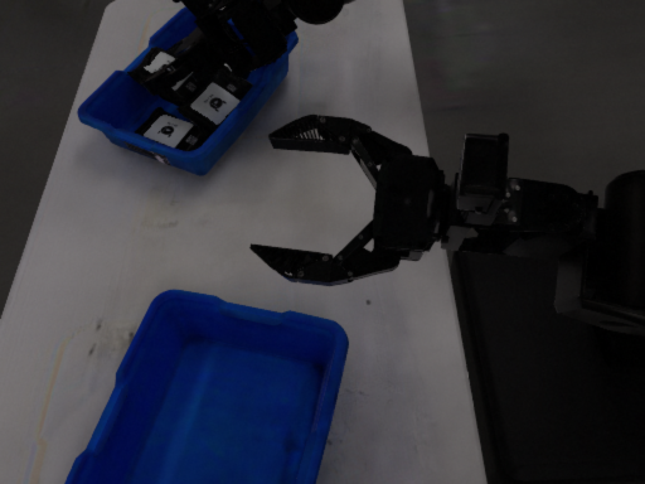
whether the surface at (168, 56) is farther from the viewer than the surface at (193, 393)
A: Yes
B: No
A
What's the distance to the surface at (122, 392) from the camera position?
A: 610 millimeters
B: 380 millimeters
A
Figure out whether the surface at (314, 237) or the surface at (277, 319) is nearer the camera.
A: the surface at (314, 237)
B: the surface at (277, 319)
B
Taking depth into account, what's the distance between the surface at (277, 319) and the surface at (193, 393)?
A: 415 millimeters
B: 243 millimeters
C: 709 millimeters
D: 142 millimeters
D
